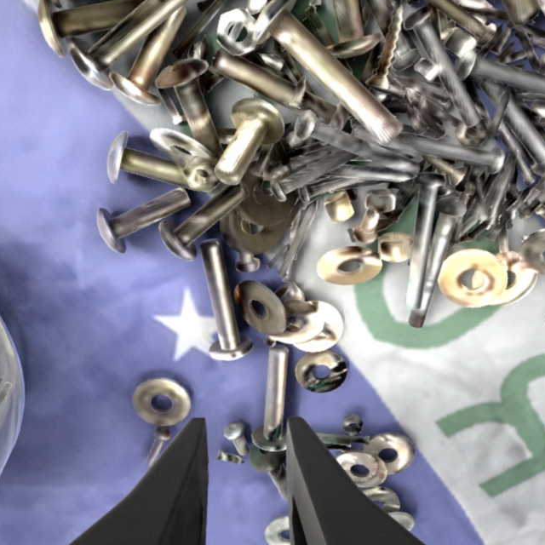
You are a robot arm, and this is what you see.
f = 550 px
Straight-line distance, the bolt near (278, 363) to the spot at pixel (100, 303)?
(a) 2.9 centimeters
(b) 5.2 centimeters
b
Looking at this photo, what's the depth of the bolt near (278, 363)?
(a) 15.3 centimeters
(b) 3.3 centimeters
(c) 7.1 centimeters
a
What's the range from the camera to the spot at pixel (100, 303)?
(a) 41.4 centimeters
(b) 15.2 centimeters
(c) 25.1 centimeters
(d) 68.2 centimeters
b
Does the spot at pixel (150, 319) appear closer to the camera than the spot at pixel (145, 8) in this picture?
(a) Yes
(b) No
b
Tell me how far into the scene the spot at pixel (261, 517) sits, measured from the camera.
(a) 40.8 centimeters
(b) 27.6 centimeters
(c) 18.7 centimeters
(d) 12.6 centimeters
c
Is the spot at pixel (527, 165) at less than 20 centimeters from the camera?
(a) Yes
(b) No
a
